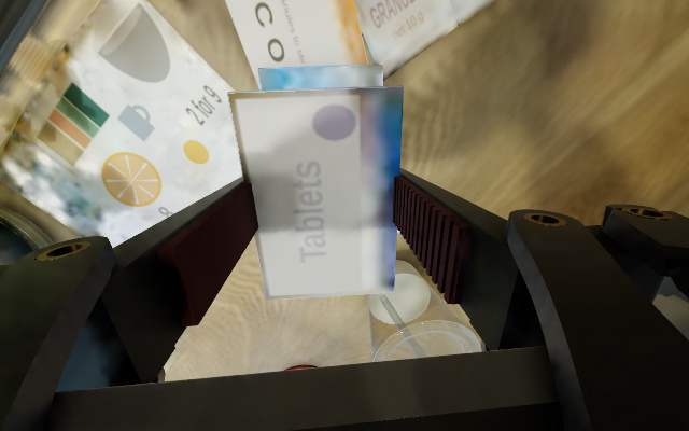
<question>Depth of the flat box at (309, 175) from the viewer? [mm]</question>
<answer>106 mm</answer>
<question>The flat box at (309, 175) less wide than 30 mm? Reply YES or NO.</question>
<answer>NO</answer>
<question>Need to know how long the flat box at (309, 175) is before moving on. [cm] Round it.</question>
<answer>10 cm</answer>
